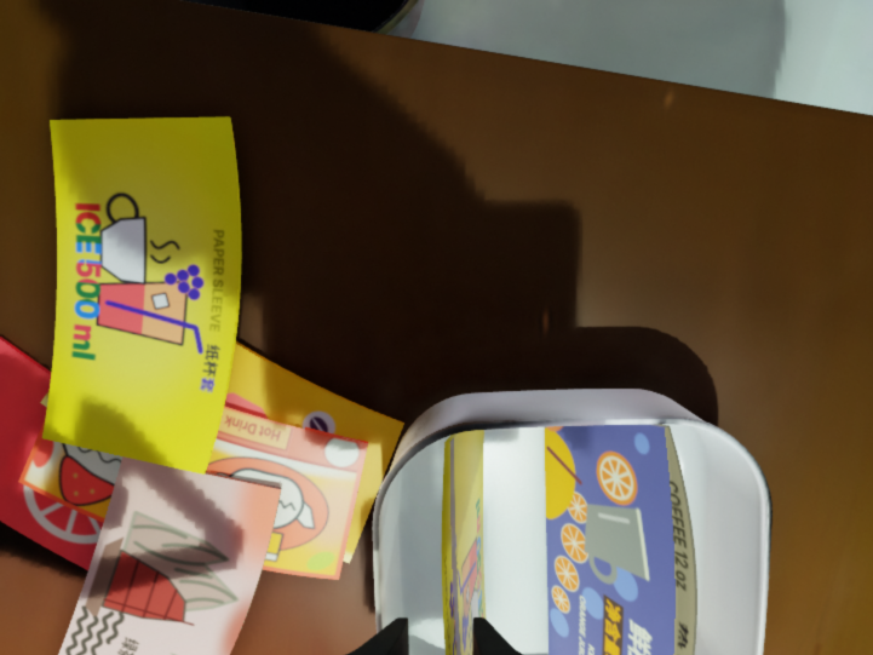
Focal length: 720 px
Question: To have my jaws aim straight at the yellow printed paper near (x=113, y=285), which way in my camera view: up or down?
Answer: Up

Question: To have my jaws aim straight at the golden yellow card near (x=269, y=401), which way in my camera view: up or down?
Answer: Up

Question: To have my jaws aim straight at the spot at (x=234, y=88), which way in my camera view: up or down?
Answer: Up

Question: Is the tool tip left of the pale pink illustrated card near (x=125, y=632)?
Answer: No

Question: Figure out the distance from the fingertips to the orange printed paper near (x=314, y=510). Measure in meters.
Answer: 0.099 m

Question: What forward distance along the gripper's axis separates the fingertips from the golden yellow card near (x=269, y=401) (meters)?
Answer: 0.087 m

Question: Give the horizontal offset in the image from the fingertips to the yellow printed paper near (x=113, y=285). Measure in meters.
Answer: Left 0.112 m

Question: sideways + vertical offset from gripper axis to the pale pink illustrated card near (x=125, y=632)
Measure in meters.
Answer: Left 0.121 m, down 0.051 m

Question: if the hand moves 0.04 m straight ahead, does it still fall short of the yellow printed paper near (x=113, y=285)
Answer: Yes

